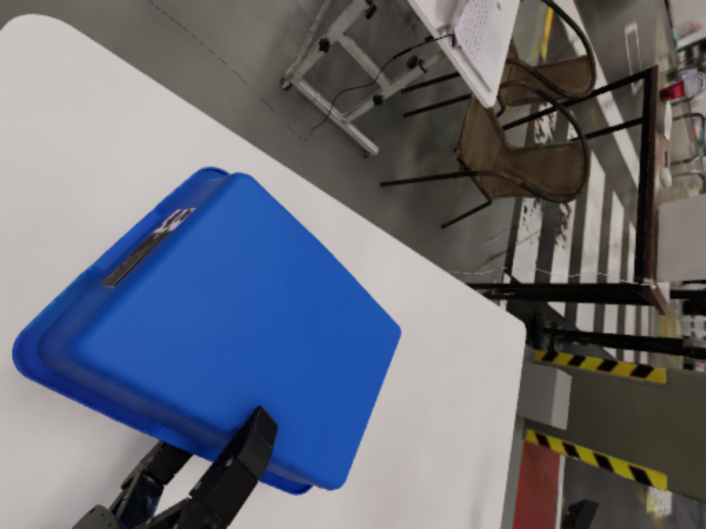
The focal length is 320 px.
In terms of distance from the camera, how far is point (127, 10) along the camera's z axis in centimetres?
102.2

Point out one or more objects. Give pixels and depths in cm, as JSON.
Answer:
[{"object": "blue bin", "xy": [196, 272], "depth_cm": 25.0}, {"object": "chair", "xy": [506, 168], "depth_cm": 166.2}, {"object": "table", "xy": [455, 59], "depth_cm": 90.9}, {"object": "desk", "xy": [644, 244], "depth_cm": 128.5}]

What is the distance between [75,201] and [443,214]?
6.231 feet

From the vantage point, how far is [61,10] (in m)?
0.922

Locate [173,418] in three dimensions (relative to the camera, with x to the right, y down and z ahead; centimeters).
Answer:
(-14.3, 12.3, 25.5)

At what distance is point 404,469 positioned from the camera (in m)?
0.627

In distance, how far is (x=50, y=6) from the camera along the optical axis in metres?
0.908

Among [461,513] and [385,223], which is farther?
[385,223]

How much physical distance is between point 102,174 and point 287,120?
1.129 m

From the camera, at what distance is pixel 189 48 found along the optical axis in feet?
3.712

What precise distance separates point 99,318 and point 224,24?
141.6 centimetres

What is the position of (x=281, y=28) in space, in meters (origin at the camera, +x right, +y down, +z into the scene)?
(-0.303, -1.008, 1.363)

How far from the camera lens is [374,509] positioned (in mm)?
575

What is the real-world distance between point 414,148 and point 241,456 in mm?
1886

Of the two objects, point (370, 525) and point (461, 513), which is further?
point (461, 513)

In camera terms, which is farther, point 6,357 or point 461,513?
point 461,513

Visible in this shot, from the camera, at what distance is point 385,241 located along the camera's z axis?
2.038 feet

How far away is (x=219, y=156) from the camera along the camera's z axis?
43.3 centimetres
